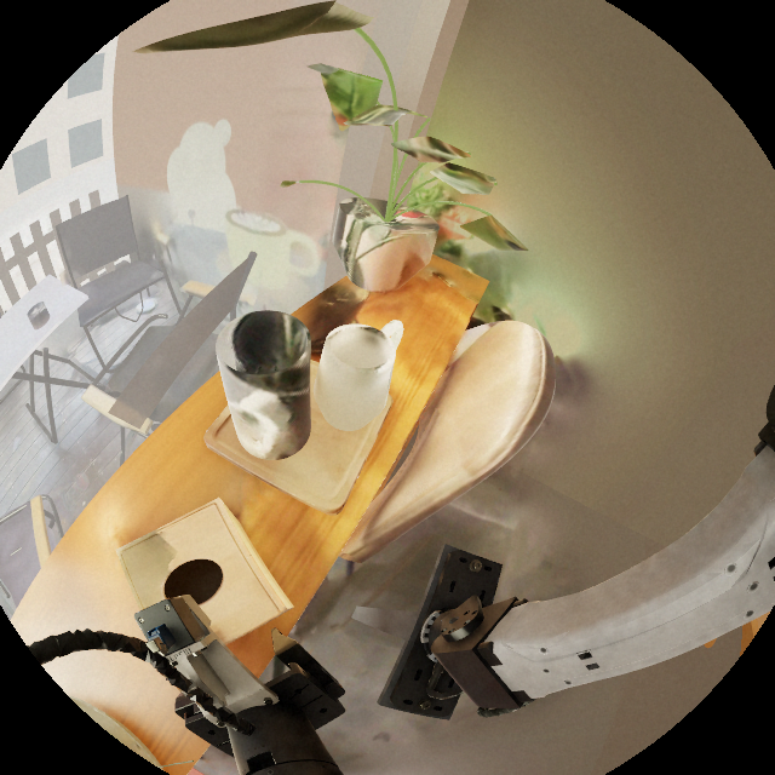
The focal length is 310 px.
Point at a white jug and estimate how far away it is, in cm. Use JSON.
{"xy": [351, 405], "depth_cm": 34.1}
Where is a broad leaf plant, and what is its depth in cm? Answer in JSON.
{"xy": [366, 228], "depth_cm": 50.6}
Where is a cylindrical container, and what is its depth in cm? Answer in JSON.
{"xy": [276, 348], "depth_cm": 33.2}
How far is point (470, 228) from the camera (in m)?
0.38
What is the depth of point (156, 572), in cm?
17.0
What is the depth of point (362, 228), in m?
0.51
